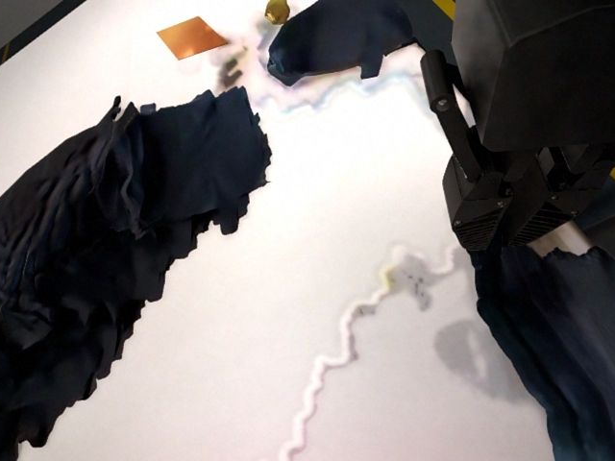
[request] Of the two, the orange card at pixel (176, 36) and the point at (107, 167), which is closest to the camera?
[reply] The point at (107, 167), by the look of it.
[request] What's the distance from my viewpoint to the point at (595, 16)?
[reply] It's roughly 83 millimeters from the lens.
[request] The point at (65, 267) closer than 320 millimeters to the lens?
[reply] no
